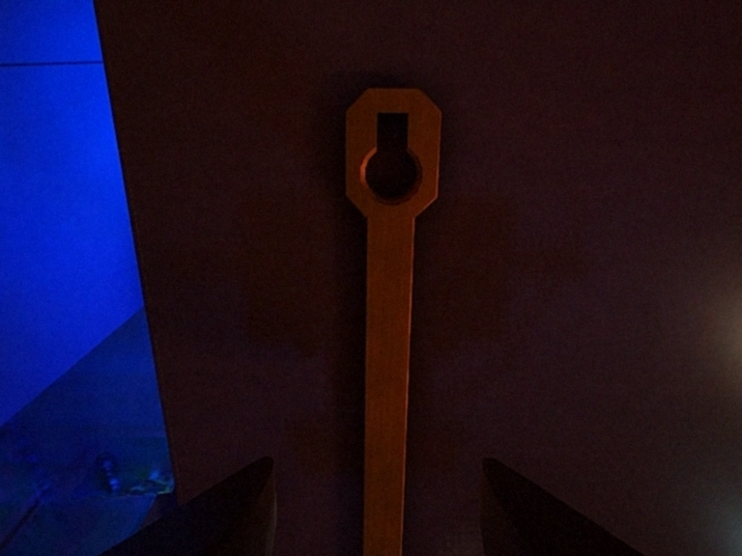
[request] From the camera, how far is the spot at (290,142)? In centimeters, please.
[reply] 10.2
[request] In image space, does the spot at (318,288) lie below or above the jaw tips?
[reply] above
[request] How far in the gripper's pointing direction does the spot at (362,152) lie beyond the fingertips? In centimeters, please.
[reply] 2.2
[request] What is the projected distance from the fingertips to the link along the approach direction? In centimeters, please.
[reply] 2.2
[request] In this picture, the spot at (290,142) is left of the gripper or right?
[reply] left
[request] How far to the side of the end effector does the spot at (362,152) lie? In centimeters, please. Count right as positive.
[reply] -0.2
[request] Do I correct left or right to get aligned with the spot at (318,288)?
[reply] left
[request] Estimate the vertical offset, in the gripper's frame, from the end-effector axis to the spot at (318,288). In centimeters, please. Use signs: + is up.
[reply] 2.3
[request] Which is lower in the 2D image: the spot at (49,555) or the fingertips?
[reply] the spot at (49,555)
